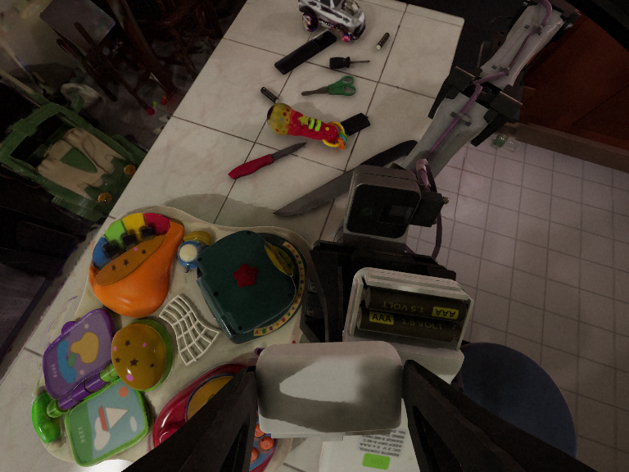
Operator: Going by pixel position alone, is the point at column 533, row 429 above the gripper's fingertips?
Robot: no
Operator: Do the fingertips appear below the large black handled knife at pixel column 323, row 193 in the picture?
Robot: yes
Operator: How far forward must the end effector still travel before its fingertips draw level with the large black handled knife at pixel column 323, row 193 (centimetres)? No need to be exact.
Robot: 42 cm
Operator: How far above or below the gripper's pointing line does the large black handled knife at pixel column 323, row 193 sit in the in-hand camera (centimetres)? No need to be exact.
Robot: 2 cm up
